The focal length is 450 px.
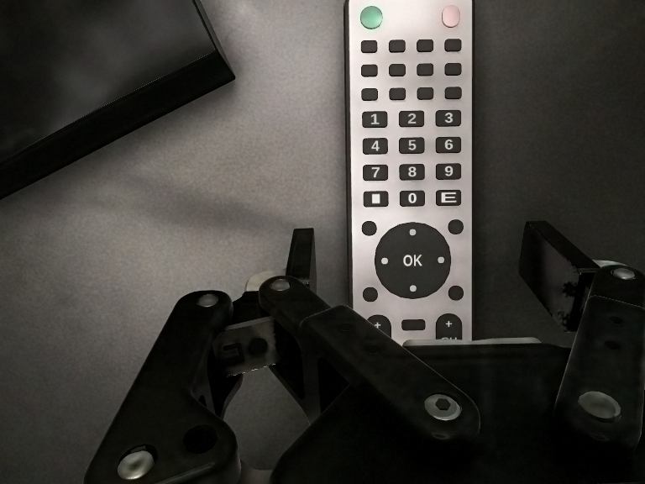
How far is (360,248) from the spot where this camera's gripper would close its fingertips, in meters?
0.020

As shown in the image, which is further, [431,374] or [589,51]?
[589,51]

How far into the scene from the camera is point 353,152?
0.560ft

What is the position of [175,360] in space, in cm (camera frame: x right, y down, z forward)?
(-3.0, 2.5, 9.4)

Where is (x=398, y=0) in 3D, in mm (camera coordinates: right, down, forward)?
(28, -89, 167)

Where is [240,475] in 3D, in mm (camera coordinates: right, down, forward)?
(-14, 41, 79)

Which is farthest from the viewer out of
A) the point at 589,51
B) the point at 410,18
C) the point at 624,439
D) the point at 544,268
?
the point at 589,51

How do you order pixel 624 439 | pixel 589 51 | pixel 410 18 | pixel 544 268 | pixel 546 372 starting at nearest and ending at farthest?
pixel 624 439 → pixel 546 372 → pixel 544 268 → pixel 410 18 → pixel 589 51

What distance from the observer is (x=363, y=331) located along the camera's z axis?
9.3 cm

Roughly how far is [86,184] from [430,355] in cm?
16.7

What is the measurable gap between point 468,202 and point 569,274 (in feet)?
0.167

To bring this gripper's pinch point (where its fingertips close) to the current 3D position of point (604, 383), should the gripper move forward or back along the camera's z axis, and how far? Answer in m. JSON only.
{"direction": "back", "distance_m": 0.094}

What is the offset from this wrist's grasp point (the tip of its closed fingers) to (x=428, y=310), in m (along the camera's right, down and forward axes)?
(0.006, 0.028, 0.002)

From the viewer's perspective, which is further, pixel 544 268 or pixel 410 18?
pixel 410 18

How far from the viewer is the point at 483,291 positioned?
0.195m

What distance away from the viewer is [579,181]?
0.630ft

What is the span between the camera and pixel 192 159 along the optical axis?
0.194 m

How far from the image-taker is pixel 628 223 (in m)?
0.192

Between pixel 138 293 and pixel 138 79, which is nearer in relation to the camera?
pixel 138 79

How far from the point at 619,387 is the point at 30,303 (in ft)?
0.708

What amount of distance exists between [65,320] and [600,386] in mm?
201

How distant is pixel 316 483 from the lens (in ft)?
0.228

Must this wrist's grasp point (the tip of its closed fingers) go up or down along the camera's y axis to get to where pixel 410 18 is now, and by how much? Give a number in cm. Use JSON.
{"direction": "up", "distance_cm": 8.2}

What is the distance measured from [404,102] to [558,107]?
72mm

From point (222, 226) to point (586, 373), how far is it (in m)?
0.149

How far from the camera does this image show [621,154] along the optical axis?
0.627 ft

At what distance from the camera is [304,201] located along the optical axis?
0.194m
